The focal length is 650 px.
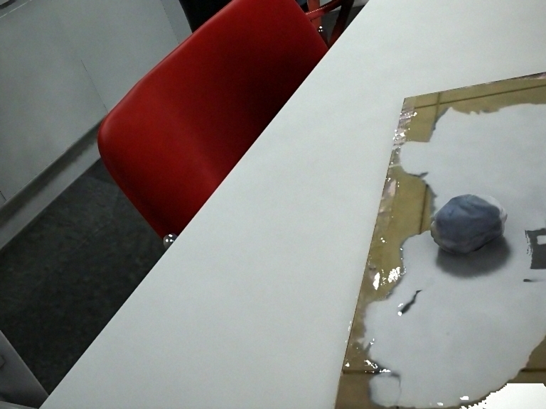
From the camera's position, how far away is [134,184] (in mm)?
569

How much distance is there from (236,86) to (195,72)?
2.50 inches

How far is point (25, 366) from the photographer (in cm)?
50.8

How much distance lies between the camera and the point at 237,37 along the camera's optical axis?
820 mm

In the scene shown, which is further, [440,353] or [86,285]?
[86,285]

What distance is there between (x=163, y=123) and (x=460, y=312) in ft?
1.41

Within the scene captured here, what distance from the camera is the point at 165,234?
58.1cm

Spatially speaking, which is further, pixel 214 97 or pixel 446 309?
pixel 214 97

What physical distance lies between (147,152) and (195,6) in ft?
2.77

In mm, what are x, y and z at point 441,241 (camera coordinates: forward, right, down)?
(313, 81, 18)

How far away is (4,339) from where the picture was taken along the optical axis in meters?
0.49

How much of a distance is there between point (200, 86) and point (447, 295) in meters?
0.53

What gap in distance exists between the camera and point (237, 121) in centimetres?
80.9

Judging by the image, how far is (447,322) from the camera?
284mm

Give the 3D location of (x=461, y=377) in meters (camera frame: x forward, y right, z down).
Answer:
(0.258, 0.074, 0.068)

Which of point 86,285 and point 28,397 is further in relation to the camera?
point 86,285

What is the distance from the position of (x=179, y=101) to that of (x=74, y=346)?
1.09m

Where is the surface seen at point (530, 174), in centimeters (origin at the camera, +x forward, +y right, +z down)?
(35.4, 13.9, -1.6)

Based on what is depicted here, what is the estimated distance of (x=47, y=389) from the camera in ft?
5.00

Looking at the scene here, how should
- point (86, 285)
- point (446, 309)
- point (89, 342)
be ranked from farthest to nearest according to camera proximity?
point (86, 285)
point (89, 342)
point (446, 309)

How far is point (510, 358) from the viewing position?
258 mm

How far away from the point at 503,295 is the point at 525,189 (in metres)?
0.08

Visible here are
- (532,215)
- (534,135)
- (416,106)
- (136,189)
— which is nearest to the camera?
(532,215)
